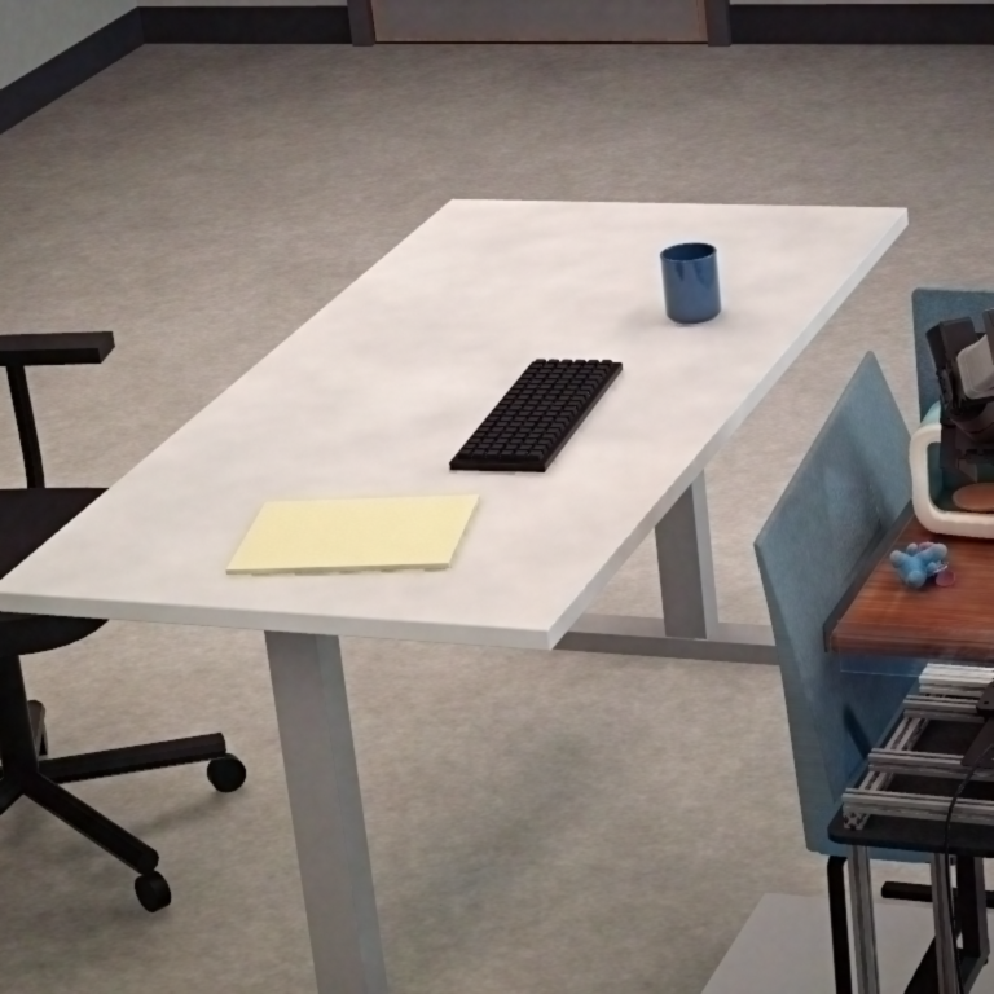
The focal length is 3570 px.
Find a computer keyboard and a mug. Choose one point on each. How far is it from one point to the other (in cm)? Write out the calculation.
Computer keyboard: pixel (540, 436), depth ≈ 464.3 cm
Mug: pixel (681, 282), depth ≈ 499.7 cm
Offset across the image ≈ 29.9 cm
Depth offset = 499.7 - 464.3 = 35.4 cm
Total distance = √(offset across the image² + depth offset²) = √(29.9² + 35.4²) = 46.3 cm
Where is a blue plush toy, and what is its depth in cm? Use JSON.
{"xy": [906, 563], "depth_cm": 426.6}
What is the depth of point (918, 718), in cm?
396.7
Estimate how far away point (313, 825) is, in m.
4.462
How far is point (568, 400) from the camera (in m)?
4.753
